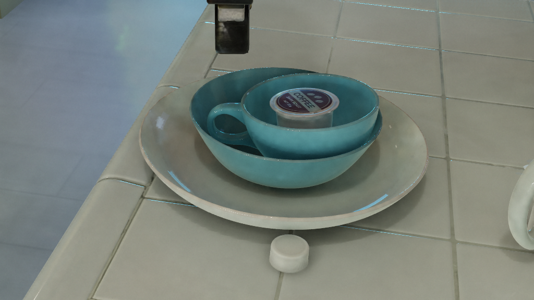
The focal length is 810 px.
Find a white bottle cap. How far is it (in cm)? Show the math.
Pixel: (282, 252)
Edges: (270, 252), (308, 255)
Span in pixels = sqrt((308 - 270)^2 + (255 - 252)^2) = 38 px
Real span ≈ 2.5 cm
Distance from the camera = focal length * real span / span in pixels = 810 * 2.5 / 38 = 53.3 cm
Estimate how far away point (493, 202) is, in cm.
60.8
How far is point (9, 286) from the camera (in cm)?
183.6
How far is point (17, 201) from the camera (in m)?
2.113
